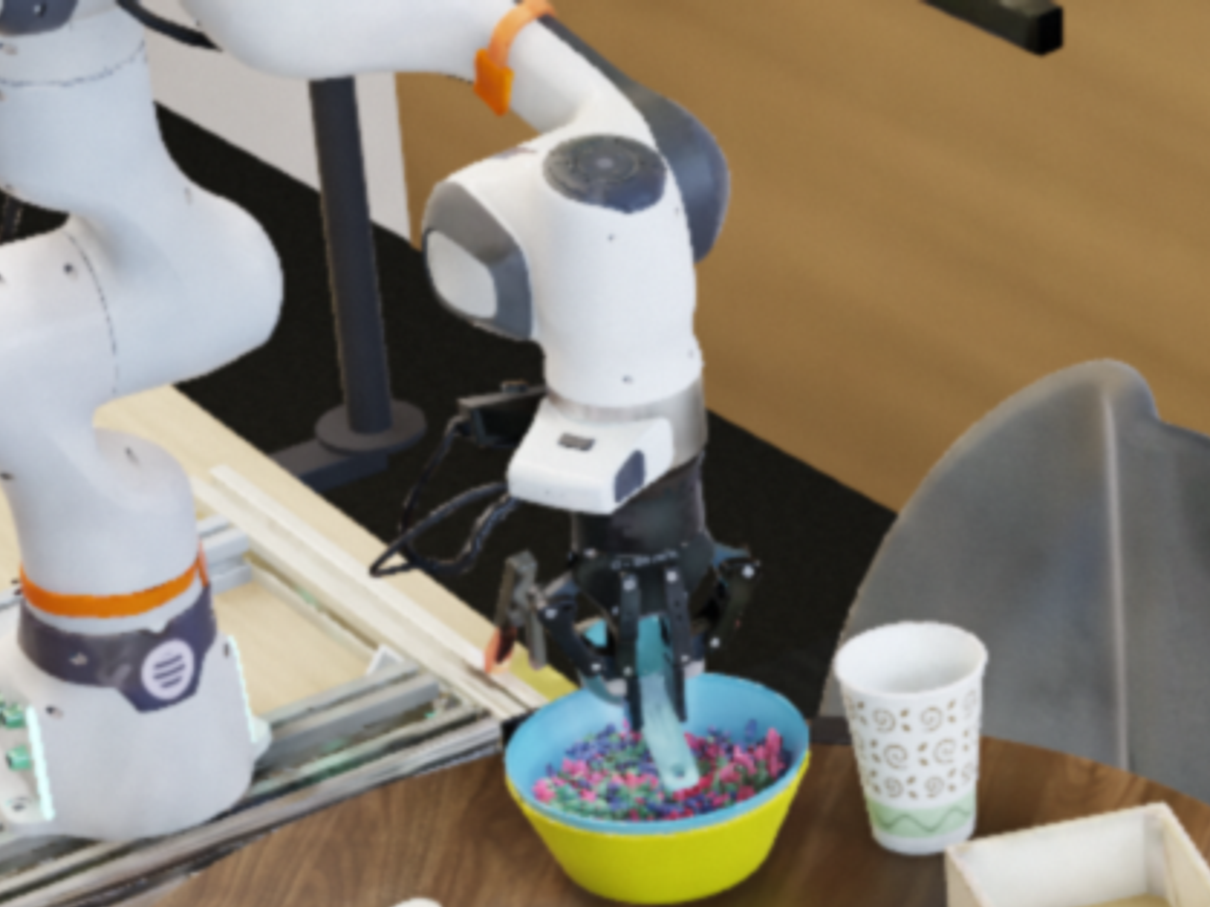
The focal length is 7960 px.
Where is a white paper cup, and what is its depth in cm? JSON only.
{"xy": [908, 706], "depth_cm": 452.2}
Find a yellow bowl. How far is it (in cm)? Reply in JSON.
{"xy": [697, 873], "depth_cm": 452.3}
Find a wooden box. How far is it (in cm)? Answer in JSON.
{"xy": [1113, 885], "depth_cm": 451.6}
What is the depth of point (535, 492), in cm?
437.0
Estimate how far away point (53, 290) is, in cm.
482.8
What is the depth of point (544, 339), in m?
4.394
